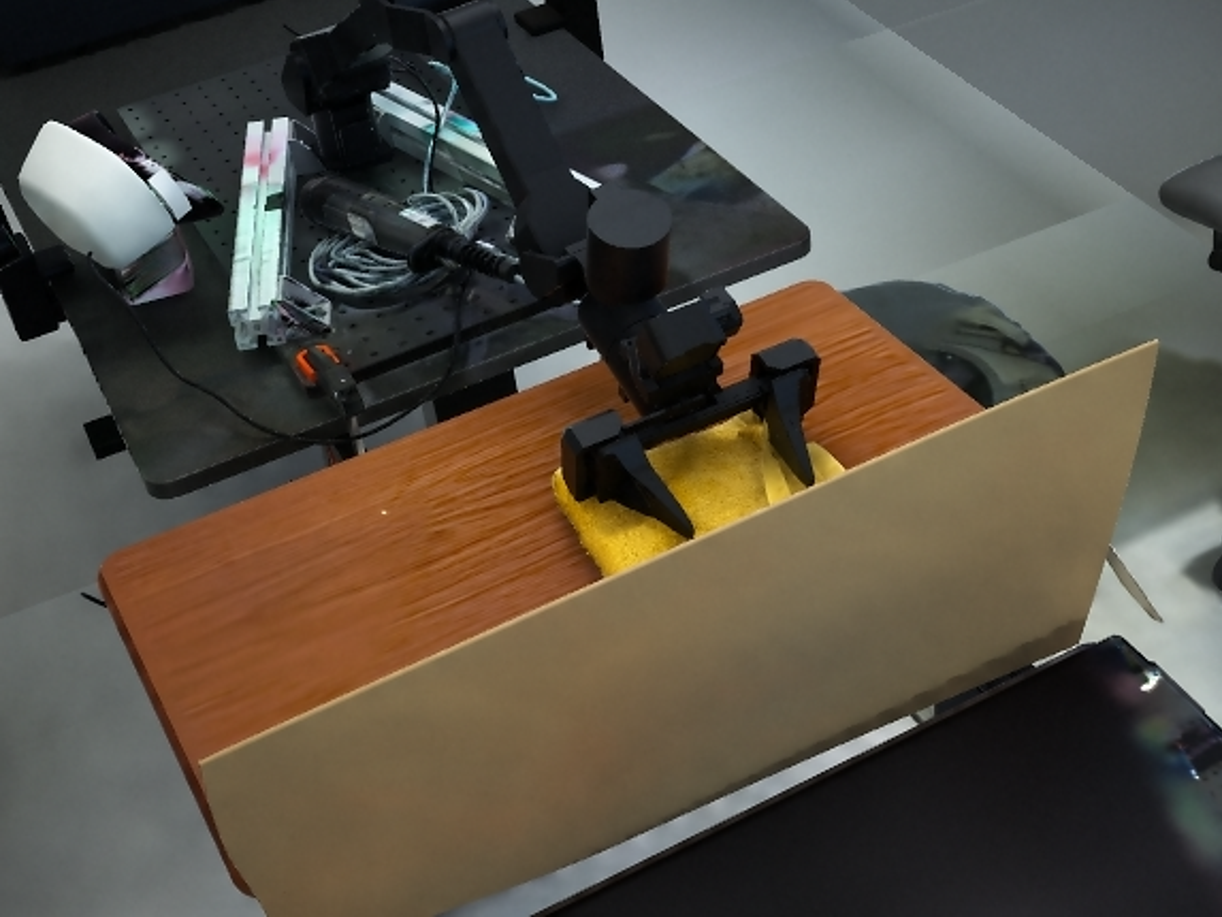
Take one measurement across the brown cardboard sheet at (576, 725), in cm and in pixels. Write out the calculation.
Real size: about 59.3 cm
Edge pixels: (239, 872), (1128, 485)
Apparent size = sqrt((1128 - 239)^2 + (872 - 485)^2) = 970 px
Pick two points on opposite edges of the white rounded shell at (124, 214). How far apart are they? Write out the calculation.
Real size: about 16.5 cm
Edge pixels: (32, 147), (191, 264)
Apparent size = sqrt((191 - 32)^2 + (264 - 147)^2) = 197 px
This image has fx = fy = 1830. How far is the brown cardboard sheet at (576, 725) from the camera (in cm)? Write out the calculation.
Distance from the camera = focal length * real size / apparent size = 1830 * 59.3 / 970 = 111.9 cm
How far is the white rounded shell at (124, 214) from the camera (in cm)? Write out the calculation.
Distance from the camera = focal length * real size / apparent size = 1830 * 16.5 / 197 = 153.3 cm
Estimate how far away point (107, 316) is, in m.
1.611
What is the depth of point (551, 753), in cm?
105.5
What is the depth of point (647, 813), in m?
1.164
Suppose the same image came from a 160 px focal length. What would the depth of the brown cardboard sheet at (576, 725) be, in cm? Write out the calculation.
Distance from the camera = focal length * real size / apparent size = 160 * 59.3 / 970 = 9.8 cm
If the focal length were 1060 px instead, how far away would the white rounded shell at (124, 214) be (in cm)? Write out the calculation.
Distance from the camera = focal length * real size / apparent size = 1060 * 16.5 / 197 = 88.8 cm
